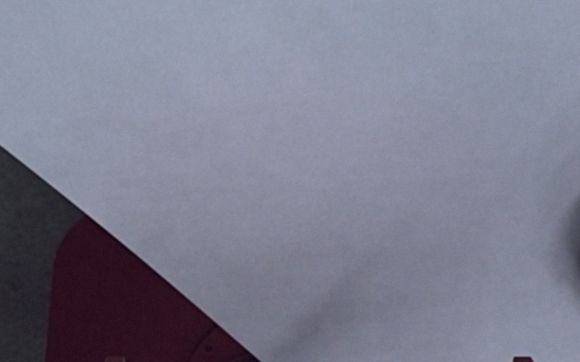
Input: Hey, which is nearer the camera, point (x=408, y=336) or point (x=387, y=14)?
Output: point (x=387, y=14)
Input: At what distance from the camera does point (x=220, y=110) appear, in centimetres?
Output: 20.4
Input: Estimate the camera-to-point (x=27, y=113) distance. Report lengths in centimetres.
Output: 19.4
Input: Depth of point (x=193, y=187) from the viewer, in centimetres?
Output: 21.3
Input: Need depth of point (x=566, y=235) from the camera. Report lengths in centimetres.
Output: 24.7
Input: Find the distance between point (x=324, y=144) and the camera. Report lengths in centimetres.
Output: 21.5
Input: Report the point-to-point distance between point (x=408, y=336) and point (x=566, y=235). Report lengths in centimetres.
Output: 7.0
